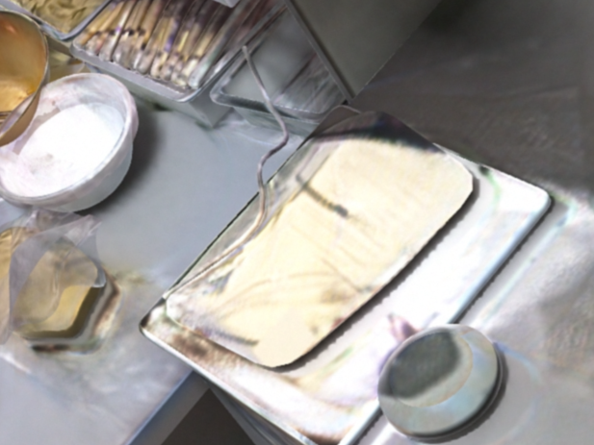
the cream dough sheet at (319, 202) distance from viewpoint: 2.1 meters.
sensor-to-white round container at (41, 168) distance: 2.5 meters.
estimated depth of pixel (422, 294): 2.0 meters.
larger camera distance pixel (559, 131) or pixel (29, 43): Pixel (29, 43).
camera depth of pixel (406, 268): 2.1 meters.
depth at pixel (563, 9): 2.2 meters.
dist the white round container at (41, 168) to the cream dough sheet at (319, 202): 0.4 meters.
depth to pixel (67, 328): 2.3 meters.
